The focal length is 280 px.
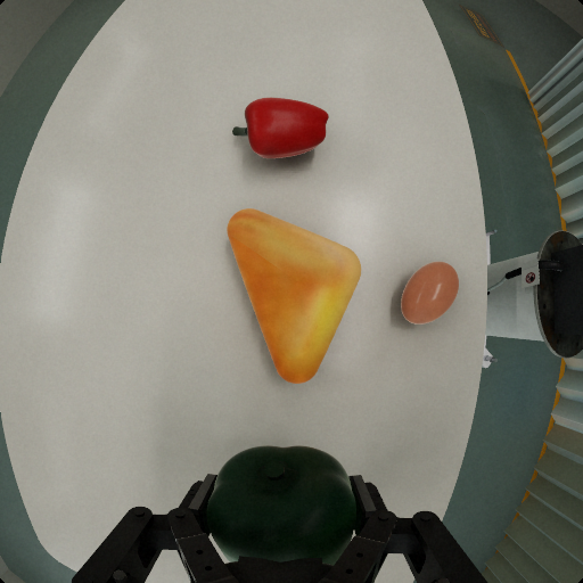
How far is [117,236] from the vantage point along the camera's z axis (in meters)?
0.24

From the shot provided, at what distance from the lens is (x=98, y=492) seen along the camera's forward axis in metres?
0.22

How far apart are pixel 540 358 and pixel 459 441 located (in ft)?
4.77

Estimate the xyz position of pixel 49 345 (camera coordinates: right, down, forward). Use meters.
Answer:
(-0.271, 0.061, 0.230)

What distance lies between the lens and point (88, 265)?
23.7cm

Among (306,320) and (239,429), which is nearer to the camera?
(306,320)

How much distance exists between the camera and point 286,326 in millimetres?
182

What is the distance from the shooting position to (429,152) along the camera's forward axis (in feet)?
0.82

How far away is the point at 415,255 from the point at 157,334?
24.6cm

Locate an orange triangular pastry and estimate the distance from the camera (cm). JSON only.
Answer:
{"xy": [309, 313], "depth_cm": 18.3}

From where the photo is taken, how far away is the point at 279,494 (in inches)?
4.01

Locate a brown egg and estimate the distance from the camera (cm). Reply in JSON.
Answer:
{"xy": [433, 301], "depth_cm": 19.8}

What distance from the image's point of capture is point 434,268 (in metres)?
0.21

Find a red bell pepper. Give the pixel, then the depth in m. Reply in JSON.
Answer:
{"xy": [296, 136], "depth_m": 0.196}

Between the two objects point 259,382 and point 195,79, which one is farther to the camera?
point 195,79

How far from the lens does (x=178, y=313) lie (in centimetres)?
23.5

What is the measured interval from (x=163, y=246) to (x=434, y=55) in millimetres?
441

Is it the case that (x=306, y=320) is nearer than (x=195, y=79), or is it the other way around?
(x=306, y=320)

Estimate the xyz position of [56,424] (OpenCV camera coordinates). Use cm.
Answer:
(-27.6, 15.6, 22.2)

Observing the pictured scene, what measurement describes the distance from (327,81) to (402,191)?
158 mm
